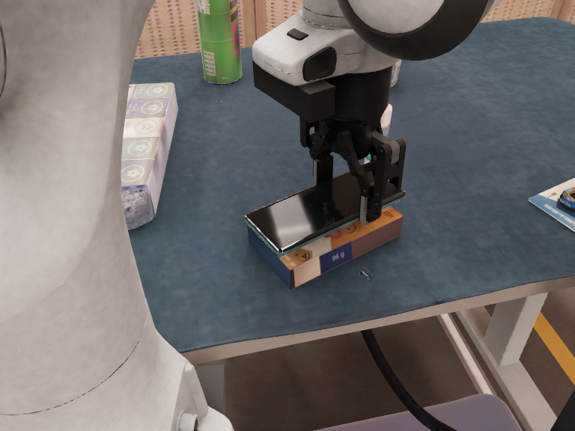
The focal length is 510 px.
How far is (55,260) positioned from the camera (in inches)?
8.67

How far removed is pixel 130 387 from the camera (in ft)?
0.945

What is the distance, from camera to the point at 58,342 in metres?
0.237

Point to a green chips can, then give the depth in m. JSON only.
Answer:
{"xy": [224, 13], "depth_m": 0.824}

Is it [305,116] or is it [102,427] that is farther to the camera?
[305,116]

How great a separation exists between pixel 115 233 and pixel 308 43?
0.773 feet

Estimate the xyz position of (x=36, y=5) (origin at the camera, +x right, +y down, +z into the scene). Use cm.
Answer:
(-8.6, -7.2, 17.6)

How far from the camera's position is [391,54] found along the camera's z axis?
12.85 inches

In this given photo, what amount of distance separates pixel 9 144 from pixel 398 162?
0.333 m

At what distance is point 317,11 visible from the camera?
41.1 cm

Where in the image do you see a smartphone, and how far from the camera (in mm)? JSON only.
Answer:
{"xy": [278, 223], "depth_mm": 526}

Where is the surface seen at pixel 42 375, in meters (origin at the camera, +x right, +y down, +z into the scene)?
(-0.117, 0.076, 0.244)

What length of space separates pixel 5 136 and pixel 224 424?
10.49 inches

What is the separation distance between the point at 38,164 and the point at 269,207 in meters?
0.340

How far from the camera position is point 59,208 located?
0.221 m

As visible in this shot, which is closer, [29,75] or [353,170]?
[29,75]

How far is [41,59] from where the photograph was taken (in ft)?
0.623

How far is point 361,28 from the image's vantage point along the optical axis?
309mm

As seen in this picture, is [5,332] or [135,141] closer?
[5,332]
